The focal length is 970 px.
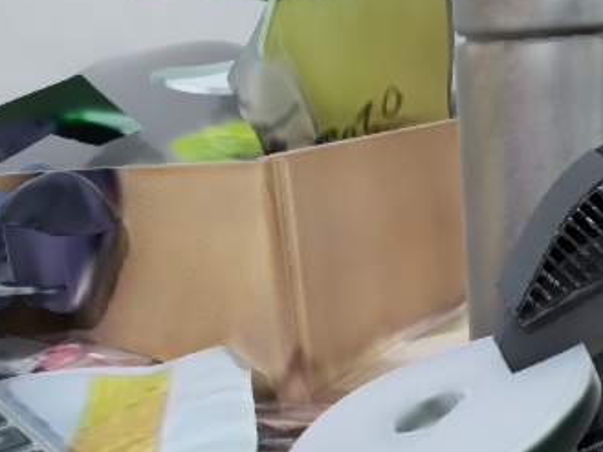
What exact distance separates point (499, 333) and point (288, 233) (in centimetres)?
19.0

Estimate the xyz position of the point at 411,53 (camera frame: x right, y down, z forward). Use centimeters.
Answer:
(5.8, -8.9, 51.4)

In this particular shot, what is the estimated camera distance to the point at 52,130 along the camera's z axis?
0.483 metres

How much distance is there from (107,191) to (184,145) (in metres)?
0.070

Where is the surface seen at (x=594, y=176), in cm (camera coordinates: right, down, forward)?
(7.1, -1.2, 23.1)

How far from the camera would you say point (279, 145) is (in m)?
0.437

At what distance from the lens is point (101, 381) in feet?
1.444

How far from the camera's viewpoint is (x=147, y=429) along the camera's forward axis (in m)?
0.386

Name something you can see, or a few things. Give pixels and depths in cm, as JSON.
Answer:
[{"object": "white envelope", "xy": [200, 419], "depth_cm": 37.3}]

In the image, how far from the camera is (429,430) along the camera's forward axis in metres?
0.237

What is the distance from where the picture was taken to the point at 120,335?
1.638 feet

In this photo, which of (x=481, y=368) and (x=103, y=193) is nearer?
(x=481, y=368)

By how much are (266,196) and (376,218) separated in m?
0.085

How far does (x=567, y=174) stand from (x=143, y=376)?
0.840 feet

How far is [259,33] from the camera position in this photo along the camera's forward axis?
1.405ft

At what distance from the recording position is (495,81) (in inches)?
12.17
